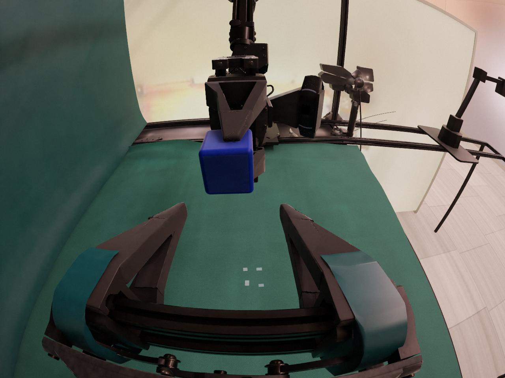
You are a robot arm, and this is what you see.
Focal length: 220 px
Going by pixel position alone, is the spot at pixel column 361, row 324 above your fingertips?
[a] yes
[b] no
[b]
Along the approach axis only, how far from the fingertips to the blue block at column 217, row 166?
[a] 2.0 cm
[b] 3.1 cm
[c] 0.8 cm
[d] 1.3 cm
[b]
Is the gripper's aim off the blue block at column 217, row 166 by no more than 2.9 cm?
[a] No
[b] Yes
[b]
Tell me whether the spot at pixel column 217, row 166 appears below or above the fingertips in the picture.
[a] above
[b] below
[a]
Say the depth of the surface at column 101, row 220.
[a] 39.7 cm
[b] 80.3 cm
[a]
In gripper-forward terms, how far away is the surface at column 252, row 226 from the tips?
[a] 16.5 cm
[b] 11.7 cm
[a]
